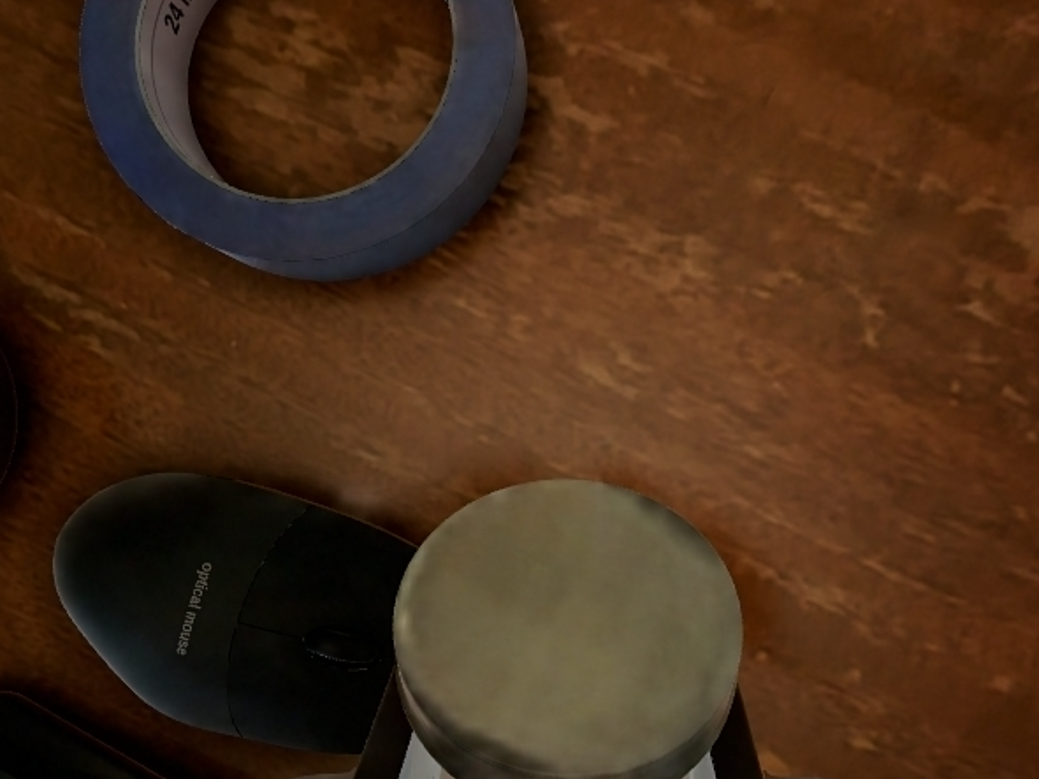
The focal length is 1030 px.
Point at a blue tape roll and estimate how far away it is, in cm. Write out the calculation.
Location: (145, 123)
Edges: (84, 101), (525, 101)
Size in pixels = 525 - 84 = 441 px
Real size ~ 10.9 cm
Depth = focal length * real size / size in pixels = 1030 * 10.9 / 441 = 25.5 cm
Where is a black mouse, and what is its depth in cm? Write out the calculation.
Location: (218, 568)
Edges: (194, 725), (255, 483)
Size in pixels = sqrt((255 - 194)**2 + (725 - 483)**2) = 250 px
Real size ~ 6.1 cm
Depth = focal length * real size / size in pixels = 1030 * 6.1 / 250 = 25.1 cm
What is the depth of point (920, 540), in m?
0.270
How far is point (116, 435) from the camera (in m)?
0.280
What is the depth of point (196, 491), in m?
0.257
